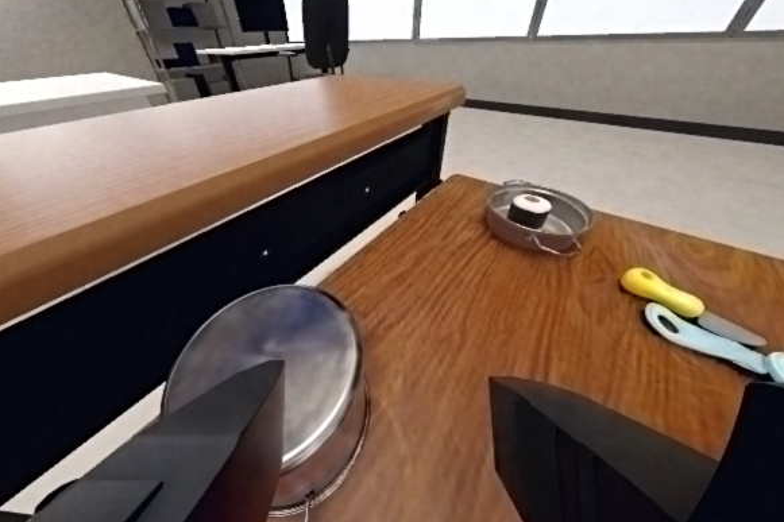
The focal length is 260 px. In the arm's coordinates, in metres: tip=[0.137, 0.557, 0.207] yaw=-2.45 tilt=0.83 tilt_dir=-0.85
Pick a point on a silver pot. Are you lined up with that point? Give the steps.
Silver pot: at (572, 211)
Where the gripper would land if lowered vertically: (383, 486)
Offset right in the picture: about 0.224 m
Offset up in the picture: about 0.217 m
Picture right, in the arm's axes = (cos(yaw), sin(yaw)) = (cos(-2.45), sin(-2.45)) = (-0.770, -0.638)
Picture up, in the arm's axes = (-sin(yaw), cos(yaw)) = (0.638, -0.770)
Move = offset right * picture right + offset up * picture up = 0.224 * (-0.770, -0.638) + 0.217 * (0.638, -0.770) = (-0.034, -0.310) m
New position = tip + move = (0.137, 0.557) + (-0.034, -0.310) = (0.103, 0.247) m
Length of the move = sqrt((-0.034)^2 + (-0.310)^2) = 0.312 m
Lined up (within 0.02 m)? 0.312 >= 0.02, so no
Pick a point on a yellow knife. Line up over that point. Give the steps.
Yellow knife: at (669, 298)
Where the gripper would land if lowered vertically: (383, 486)
Offset right in the picture: about 0.232 m
Offset up in the picture: about 0.104 m
Picture right, in the arm's axes = (cos(yaw), sin(yaw)) = (cos(-2.45), sin(-2.45)) = (-0.770, -0.638)
Picture up, in the arm's axes = (-sin(yaw), cos(yaw)) = (0.638, -0.770)
Move = offset right * picture right + offset up * picture up = 0.232 * (-0.770, -0.638) + 0.104 * (0.638, -0.770) = (-0.112, -0.228) m
New position = tip + move = (0.137, 0.557) + (-0.112, -0.228) = (0.025, 0.329) m
Length of the move = sqrt((-0.112)^2 + (-0.228)^2) = 0.254 m
Lined up before the move (within 0.02 m)? 0.254 >= 0.02, so no
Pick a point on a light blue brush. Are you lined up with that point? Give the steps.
Light blue brush: at (714, 344)
Where the gripper would land if lowered vertically: (383, 486)
Offset right in the picture: about 0.236 m
Offset up in the picture: about 0.069 m
Picture right, in the arm's axes = (cos(yaw), sin(yaw)) = (cos(-2.45), sin(-2.45)) = (-0.770, -0.638)
Picture up, in the arm's axes = (-sin(yaw), cos(yaw)) = (0.638, -0.770)
Move = offset right * picture right + offset up * picture up = 0.236 * (-0.770, -0.638) + 0.069 * (0.638, -0.770) = (-0.138, -0.204) m
New position = tip + move = (0.137, 0.557) + (-0.138, -0.204) = (-0.001, 0.353) m
Length of the move = sqrt((-0.138)^2 + (-0.204)^2) = 0.246 m
Lined up (within 0.02 m)? 0.246 >= 0.02, so no
